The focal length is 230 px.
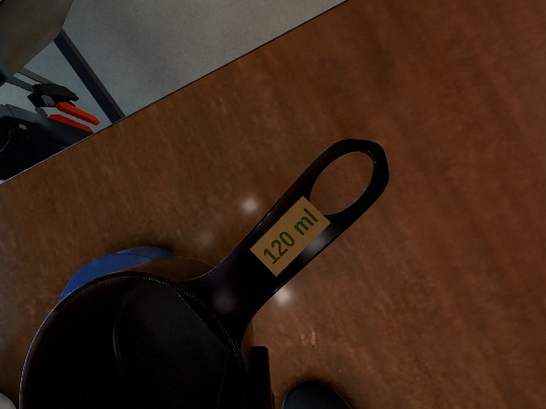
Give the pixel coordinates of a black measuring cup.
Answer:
[163,339]

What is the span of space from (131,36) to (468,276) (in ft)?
4.428

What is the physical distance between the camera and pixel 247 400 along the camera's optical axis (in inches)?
3.00

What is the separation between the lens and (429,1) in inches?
6.96

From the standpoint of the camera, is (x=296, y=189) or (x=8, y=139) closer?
(x=296, y=189)

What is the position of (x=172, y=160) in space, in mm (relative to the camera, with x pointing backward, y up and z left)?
(-190, 38, 87)

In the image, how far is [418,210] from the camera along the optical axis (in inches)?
7.19

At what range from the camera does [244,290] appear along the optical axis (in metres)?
0.076

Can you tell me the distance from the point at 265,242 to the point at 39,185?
0.243 meters

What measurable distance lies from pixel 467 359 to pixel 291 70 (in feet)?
0.831

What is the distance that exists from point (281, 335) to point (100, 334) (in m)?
0.124

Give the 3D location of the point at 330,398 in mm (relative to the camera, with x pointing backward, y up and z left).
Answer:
(-178, -136, -39)

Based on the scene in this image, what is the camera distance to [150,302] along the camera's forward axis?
11.7 cm

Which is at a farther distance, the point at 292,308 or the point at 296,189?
the point at 292,308

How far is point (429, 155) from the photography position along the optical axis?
18.1cm

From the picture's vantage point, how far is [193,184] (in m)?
0.190

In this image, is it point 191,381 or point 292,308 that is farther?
point 292,308

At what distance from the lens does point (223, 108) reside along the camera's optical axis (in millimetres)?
187
